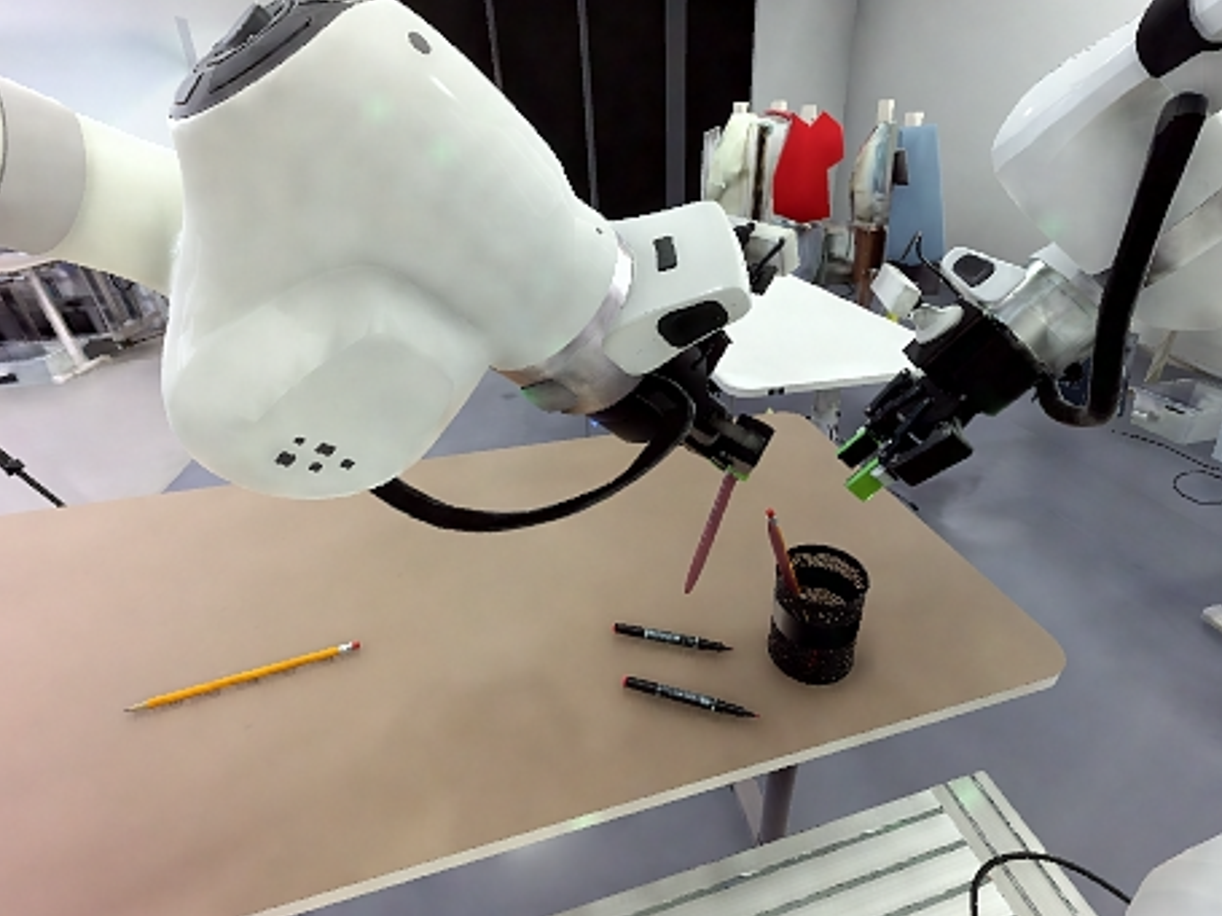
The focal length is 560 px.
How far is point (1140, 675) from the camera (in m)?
1.583
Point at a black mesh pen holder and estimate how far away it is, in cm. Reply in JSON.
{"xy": [817, 635], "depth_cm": 48.8}
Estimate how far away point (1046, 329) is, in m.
0.414
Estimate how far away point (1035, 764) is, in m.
1.359
